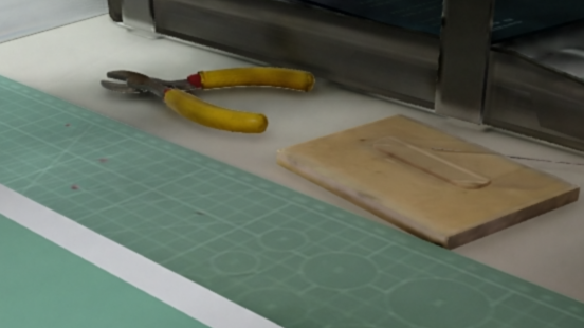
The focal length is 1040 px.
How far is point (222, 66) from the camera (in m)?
0.571
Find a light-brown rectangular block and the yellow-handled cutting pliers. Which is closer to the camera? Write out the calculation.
Light-brown rectangular block: at (368, 159), depth ≈ 43.9 cm
Yellow-handled cutting pliers: at (167, 93), depth ≈ 51.1 cm
Comparison: 43.9 < 51.1
Answer: light-brown rectangular block
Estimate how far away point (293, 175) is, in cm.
44.3
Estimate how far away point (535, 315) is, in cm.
33.7
